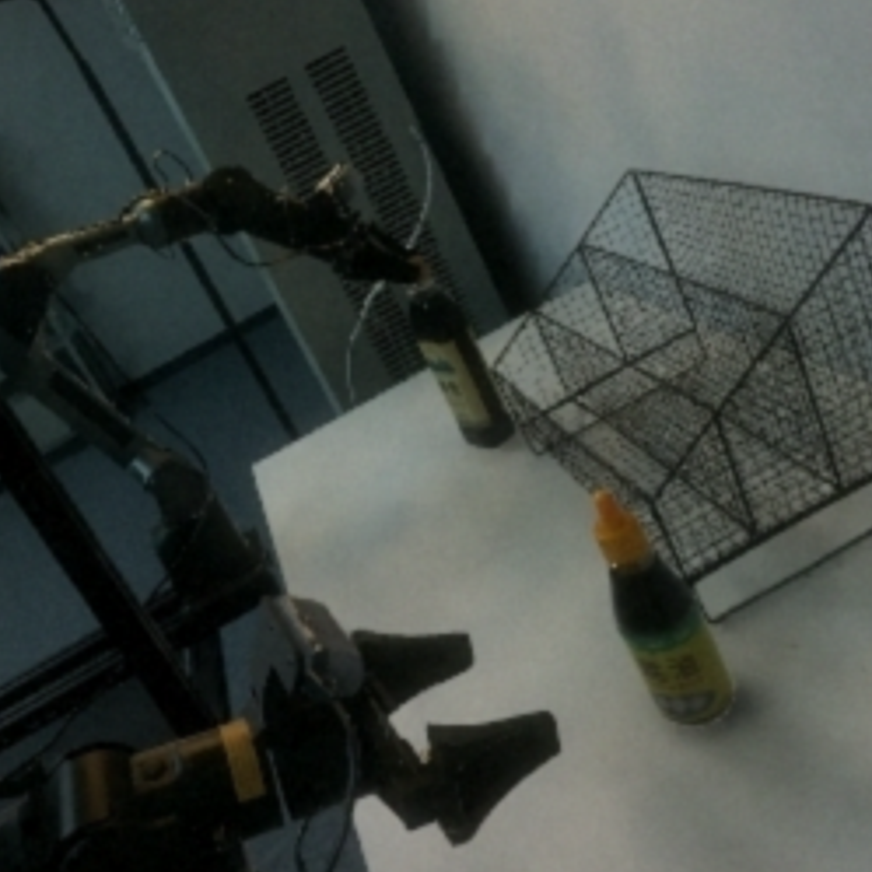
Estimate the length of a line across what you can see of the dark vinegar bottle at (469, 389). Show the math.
True size ≈ 21.7 cm
Edge pixels: (420, 283), (497, 448)
Size in pixels = √((497 − 420)² + (448 − 283)²) = 182 px
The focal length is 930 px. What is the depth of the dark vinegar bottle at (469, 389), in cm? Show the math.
Distance from the camera = focal length × true size ÷ size in pixels = 930 × 21.7 ÷ 182 = 110.9 cm
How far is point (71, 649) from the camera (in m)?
1.14
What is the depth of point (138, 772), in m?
0.48
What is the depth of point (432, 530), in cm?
100.1
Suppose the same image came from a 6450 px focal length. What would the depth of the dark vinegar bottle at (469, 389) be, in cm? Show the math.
Distance from the camera = focal length × true size ÷ size in pixels = 6450 × 21.7 ÷ 182 = 769.0 cm
